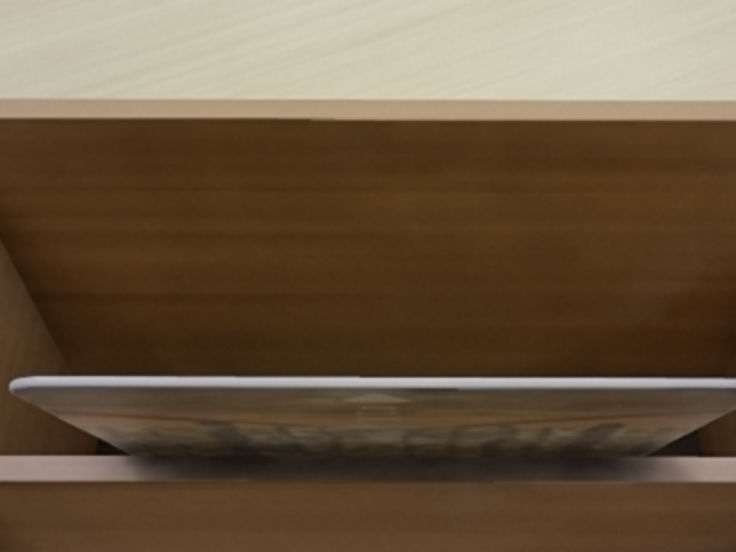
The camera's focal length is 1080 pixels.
Prompt: I'd like to know which is nearer the camera: the spot at pixel (686, 144) or the spot at pixel (84, 265).
Response: the spot at pixel (686, 144)

Prompt: what depth is the spot at pixel (686, 242) at
[cm]
Response: 12.3 centimetres

Prompt: Distance of the spot at pixel (456, 494) from the lens in cm?
Response: 10.7 centimetres

Prompt: Can you tell how far the spot at pixel (608, 233) is from the camera in cm?
Response: 12.1 centimetres

Prompt: depth from camera for the spot at pixel (158, 526)
[cm]
Response: 11.6 centimetres

Prompt: Compute the depth of the spot at pixel (104, 152) in camera coordinates. [cm]
Response: 11.1 centimetres

Prompt: Distance, the spot at pixel (104, 152) to the spot at pixel (686, 144) in cm?
Response: 5.9 centimetres

